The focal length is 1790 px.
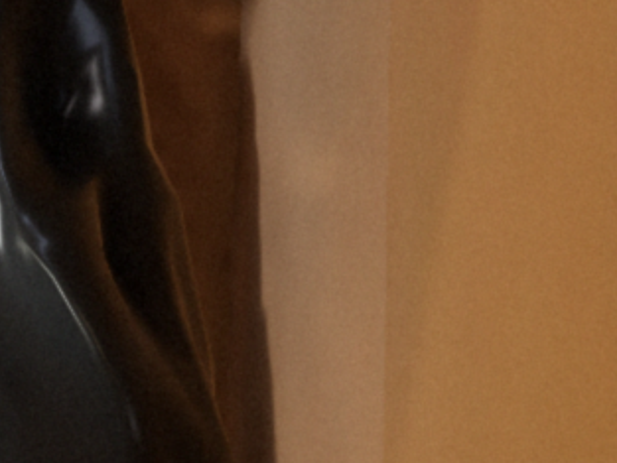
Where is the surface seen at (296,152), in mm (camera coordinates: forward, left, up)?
(459, 3, 20)

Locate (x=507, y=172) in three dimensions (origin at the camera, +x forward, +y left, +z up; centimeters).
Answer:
(28.2, -3.1, 0.9)

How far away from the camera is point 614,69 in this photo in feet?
0.797

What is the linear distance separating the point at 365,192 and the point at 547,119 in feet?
0.354

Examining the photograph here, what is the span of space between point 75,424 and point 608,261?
18.8 cm

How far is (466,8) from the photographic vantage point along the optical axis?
311 millimetres

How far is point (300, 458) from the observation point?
421 mm

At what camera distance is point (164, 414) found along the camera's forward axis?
0.412m

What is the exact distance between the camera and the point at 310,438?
0.411 metres

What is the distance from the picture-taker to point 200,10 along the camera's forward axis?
583mm

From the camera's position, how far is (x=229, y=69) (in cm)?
58.0

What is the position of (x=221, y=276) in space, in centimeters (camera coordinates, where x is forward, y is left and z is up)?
(56.2, 2.7, -1.4)

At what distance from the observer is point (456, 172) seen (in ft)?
1.012

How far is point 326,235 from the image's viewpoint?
411 mm
